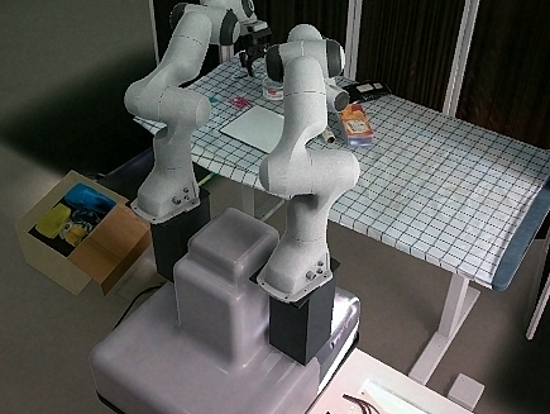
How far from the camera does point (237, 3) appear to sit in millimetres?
2158

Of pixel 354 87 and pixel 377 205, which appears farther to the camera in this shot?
pixel 354 87

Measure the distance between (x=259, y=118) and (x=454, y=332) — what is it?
1129 millimetres

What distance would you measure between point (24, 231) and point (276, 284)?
4.556 feet

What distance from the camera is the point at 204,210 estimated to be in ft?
7.124

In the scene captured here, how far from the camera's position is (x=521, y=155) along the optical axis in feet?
7.547

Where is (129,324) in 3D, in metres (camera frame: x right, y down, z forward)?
(-0.469, 0.379, 2.191)

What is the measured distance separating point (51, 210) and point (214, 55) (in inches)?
41.36

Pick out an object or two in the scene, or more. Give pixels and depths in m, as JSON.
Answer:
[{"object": "orange food box", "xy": [347, 119], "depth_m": 2.362}, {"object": "yellow bag", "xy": [56, 220], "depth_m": 2.835}, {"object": "carton", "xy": [130, 231], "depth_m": 2.770}]

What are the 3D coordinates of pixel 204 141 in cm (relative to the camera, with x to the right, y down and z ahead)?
(-24.9, -23.2, 234.1)

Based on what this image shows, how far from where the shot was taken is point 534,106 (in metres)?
2.488

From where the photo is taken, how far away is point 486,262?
191.2cm

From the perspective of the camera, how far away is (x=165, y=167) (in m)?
1.998

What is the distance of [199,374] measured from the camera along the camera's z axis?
2058 millimetres

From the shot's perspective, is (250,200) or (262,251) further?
(250,200)

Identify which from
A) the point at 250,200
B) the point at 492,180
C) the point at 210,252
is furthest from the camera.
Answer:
the point at 250,200

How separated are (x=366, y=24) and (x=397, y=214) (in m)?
1.144

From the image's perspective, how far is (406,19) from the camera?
8.481 ft
